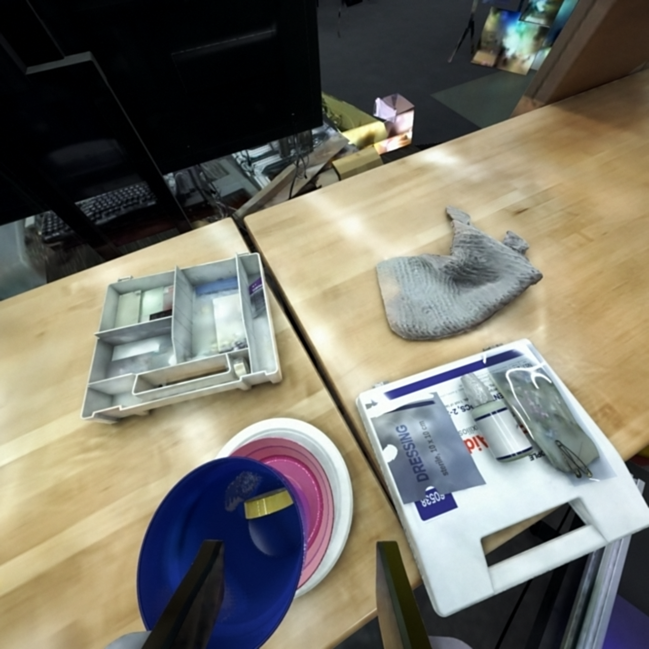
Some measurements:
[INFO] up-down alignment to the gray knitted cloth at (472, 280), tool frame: 0.139m up
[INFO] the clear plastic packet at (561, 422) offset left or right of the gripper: 0.253m to the right
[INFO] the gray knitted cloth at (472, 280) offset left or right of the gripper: 0.222m to the right
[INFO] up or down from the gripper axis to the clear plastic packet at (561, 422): down
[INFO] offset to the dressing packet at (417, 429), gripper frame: 0.107m to the right, then 0.033m down, then 0.194m forward
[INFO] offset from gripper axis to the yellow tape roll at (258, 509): 0.049m to the left, then 0.080m down
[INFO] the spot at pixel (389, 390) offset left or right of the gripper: 0.083m to the right
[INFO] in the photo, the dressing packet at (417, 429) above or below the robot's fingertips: above
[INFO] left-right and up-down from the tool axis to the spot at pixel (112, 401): 0.266m to the left, then 0.023m down
